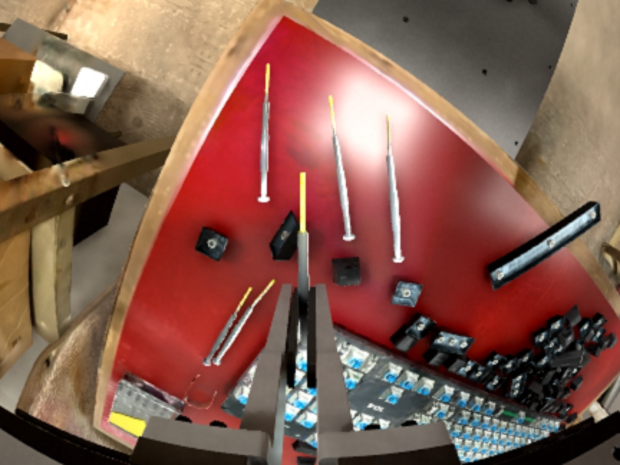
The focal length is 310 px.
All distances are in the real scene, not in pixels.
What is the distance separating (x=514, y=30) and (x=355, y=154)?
60.6cm

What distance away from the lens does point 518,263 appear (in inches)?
7.60

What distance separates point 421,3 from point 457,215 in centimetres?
50.2

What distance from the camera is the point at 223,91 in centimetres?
16.1

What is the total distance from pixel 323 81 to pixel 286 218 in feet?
0.276

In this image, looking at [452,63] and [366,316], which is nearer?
[366,316]

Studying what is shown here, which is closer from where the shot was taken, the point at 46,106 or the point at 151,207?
the point at 151,207

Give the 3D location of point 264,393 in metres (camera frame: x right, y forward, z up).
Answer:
(-0.011, 0.070, -0.041)

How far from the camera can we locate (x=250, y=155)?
17.4cm

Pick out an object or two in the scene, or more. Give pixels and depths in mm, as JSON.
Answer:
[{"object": "upturned spacebar keycap", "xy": [559, 231], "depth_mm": 183}, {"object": "precision screwdriver", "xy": [250, 309], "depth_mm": 208}]

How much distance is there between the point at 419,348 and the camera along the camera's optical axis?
0.741 ft

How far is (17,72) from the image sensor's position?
0.475 meters

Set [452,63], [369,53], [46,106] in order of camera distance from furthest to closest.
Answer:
[46,106] > [452,63] > [369,53]

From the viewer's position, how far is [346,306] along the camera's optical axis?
211mm

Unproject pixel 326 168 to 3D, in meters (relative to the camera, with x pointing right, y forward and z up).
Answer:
(0.010, 0.177, 0.037)

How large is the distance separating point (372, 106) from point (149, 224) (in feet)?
0.528

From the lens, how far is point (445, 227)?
0.189 meters

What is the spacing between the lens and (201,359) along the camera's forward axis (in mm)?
234
